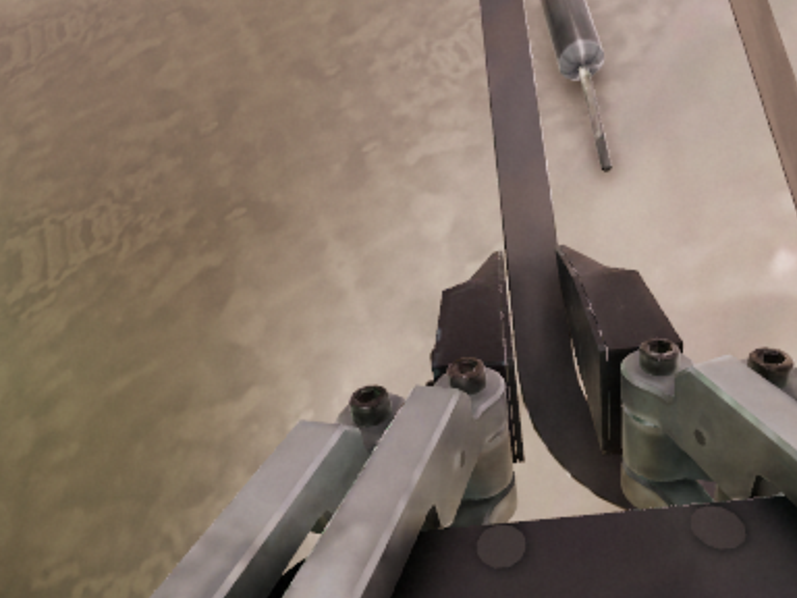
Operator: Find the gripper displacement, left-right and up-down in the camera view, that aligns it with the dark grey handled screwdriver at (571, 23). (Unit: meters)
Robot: right 0.042 m; up 0.055 m
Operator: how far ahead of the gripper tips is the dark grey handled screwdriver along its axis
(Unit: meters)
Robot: 0.226 m
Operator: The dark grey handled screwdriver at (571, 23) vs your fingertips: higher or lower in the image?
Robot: higher
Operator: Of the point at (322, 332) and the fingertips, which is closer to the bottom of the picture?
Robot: the point at (322, 332)
